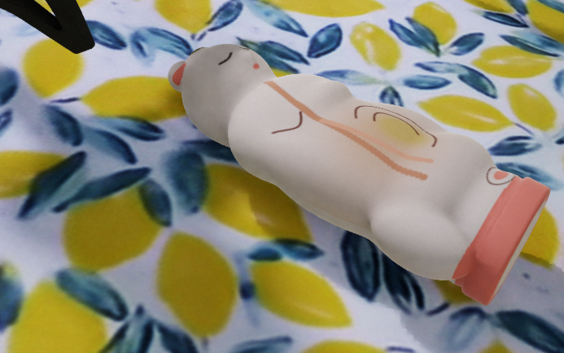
1. Find the distance between pixel (304, 179) and the camera.
44.1 cm.
2. how far away is pixel (197, 76) from pixel (304, 179)
9.5 cm.
3. Guess how far the tall white figurine located at (302, 143) is from the lens.
44.4 cm.
4. Can you tell how far pixel (45, 30) is from the camera?
45.0 cm.
5. Which has the lower depth value, pixel (502, 206) or pixel (197, 76)?
Pixel (502, 206).
6. Depth estimate for pixel (504, 198), please.
43.2 cm.
7. Pixel (233, 139) — depth?
46.7 cm.
